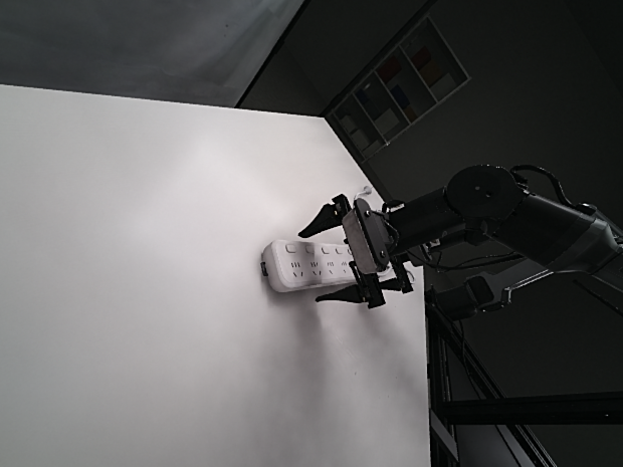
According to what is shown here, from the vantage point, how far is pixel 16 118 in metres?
0.196

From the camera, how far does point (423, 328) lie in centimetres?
59.9

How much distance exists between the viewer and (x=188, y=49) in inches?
24.78

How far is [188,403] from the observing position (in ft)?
0.618

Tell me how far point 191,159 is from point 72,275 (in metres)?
0.195

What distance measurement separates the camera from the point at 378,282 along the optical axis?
1.034 feet

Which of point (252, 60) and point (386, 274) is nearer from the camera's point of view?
point (386, 274)

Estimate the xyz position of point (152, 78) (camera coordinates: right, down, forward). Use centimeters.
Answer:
(-45.2, -44.1, 63.6)

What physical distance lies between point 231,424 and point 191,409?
40 millimetres

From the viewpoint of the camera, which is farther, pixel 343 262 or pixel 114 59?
pixel 114 59

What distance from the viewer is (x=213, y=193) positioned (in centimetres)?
31.2

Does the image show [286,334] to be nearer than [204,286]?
No

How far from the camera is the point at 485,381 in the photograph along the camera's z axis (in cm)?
73.0

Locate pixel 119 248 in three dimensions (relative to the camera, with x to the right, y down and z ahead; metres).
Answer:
(-0.174, 0.013, 0.204)

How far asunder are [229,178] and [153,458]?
0.309 meters

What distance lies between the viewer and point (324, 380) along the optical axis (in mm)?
296

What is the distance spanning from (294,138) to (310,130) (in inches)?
5.79
